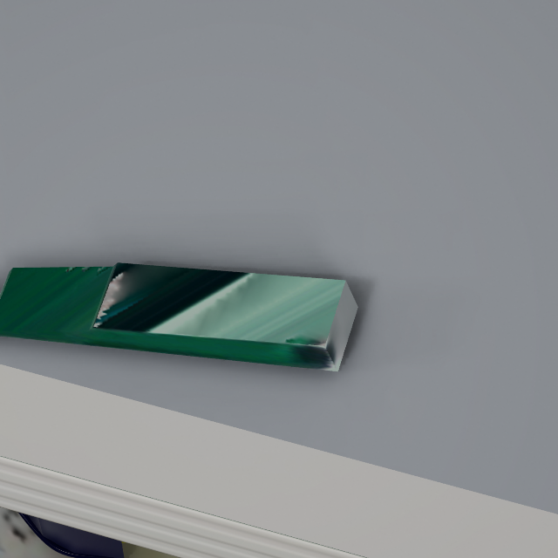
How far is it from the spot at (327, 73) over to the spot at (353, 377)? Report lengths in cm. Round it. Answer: 10
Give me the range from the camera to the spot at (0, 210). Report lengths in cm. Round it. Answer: 54
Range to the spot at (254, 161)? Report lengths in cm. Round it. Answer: 55
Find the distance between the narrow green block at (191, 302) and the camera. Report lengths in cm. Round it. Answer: 51
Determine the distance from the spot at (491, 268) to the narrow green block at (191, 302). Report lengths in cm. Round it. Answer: 8
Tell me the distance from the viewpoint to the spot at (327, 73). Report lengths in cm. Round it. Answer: 56
